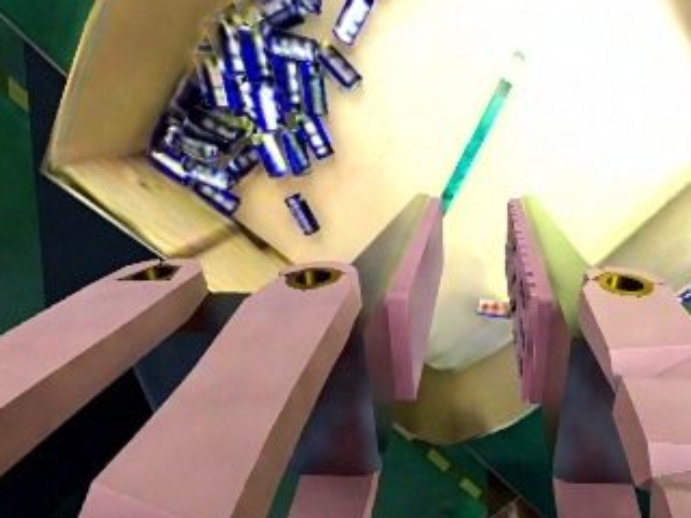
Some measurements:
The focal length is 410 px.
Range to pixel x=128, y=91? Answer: 18.5 cm.
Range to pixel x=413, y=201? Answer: 9.9 cm.
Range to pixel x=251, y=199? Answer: 21.5 cm.
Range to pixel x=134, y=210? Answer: 19.1 cm.
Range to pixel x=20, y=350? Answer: 4.2 cm.
